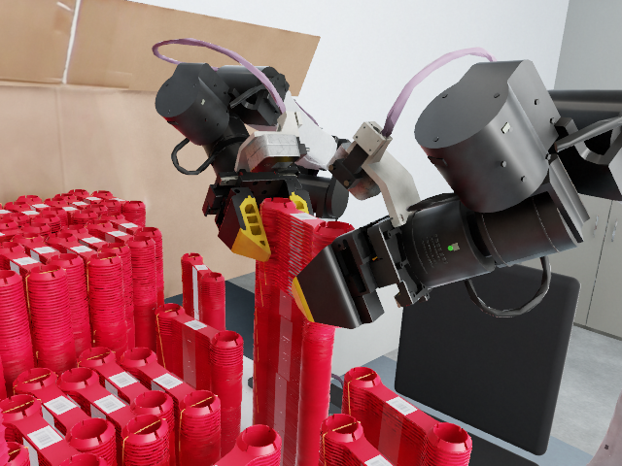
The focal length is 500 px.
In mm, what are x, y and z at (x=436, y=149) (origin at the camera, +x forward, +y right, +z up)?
(273, 69, 45)

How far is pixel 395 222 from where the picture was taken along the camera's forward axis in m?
0.35

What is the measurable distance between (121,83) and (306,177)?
1.772ft

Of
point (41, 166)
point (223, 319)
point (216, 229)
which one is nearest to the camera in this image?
point (223, 319)

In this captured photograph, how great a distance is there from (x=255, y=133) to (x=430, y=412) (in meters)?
1.98

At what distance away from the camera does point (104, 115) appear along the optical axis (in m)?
1.10

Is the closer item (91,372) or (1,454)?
(1,454)

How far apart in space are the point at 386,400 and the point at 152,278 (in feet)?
1.14

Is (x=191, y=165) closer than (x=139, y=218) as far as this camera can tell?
No

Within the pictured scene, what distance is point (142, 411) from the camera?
0.44m

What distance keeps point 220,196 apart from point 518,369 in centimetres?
103.2

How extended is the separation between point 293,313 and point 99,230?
300 millimetres

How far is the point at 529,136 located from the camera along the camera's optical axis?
275mm

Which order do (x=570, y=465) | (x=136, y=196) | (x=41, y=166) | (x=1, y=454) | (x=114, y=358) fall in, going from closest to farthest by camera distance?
(x=1, y=454) → (x=114, y=358) → (x=41, y=166) → (x=136, y=196) → (x=570, y=465)

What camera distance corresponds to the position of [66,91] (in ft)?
3.38

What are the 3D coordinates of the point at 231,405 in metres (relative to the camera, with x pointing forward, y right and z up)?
(0.589, -0.094, -0.204)

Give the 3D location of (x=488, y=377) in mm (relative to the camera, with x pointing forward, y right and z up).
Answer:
(1312, 466, -379)

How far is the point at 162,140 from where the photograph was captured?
4.047ft

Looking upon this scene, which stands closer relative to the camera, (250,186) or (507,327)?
(250,186)

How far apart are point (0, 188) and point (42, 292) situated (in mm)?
584

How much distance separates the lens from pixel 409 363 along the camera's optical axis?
1460 mm

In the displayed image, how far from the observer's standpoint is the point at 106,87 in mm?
1070

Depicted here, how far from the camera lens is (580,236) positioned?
311 millimetres
